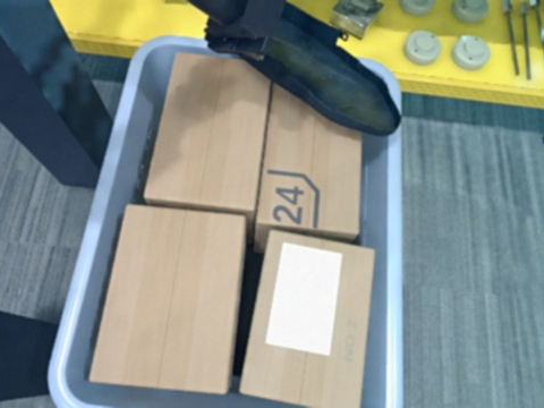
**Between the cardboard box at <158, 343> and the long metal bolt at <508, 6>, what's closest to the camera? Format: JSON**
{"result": "cardboard box"}

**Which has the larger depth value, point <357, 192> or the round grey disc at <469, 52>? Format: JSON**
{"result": "round grey disc at <469, 52>"}

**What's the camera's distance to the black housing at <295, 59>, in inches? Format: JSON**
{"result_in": 27.5}

